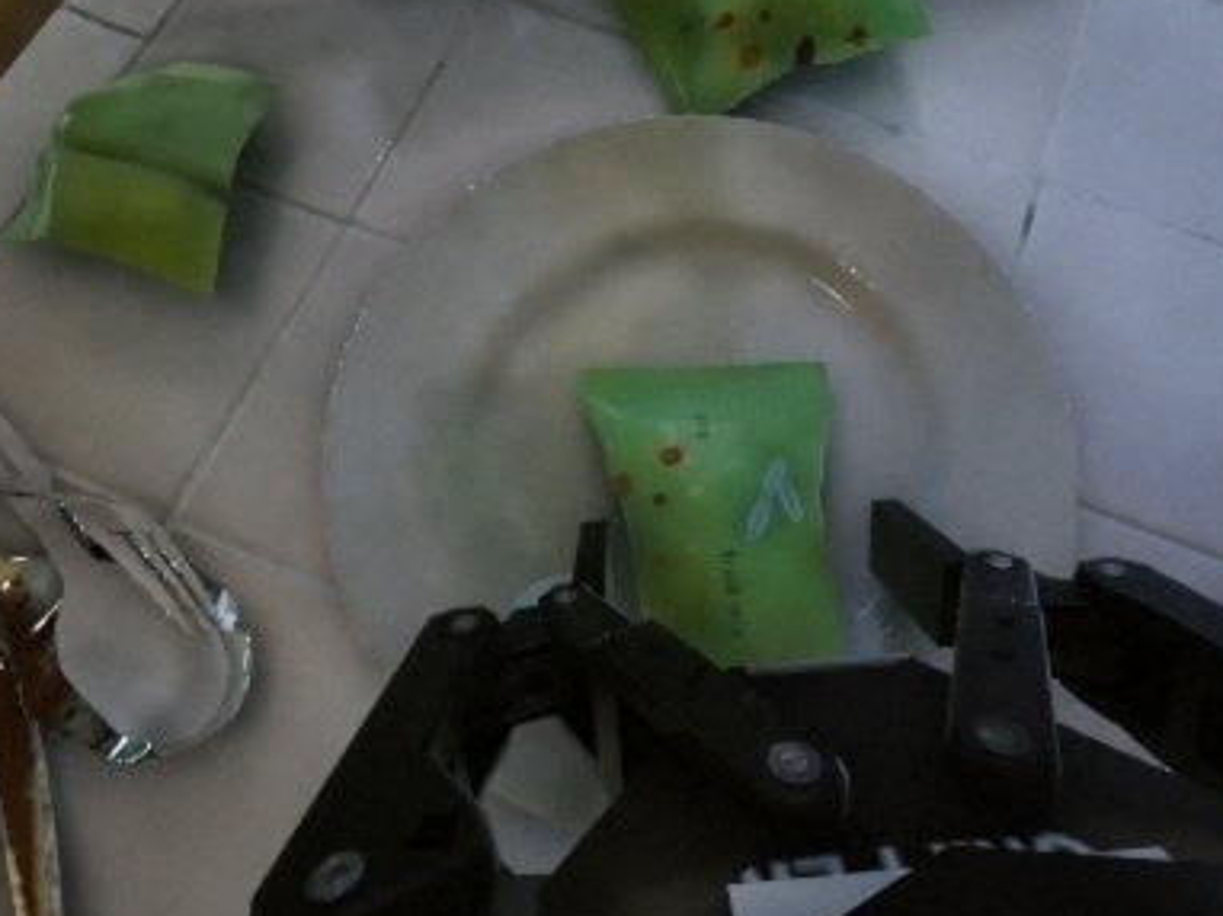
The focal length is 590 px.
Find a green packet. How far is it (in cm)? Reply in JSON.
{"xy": [164, 168], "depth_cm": 18.5}
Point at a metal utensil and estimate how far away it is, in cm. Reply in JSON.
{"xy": [24, 795], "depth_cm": 15.9}
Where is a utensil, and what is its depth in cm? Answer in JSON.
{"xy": [11, 578], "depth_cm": 16.9}
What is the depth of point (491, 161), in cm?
21.3
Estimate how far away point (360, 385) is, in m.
0.17
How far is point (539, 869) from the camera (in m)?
0.16
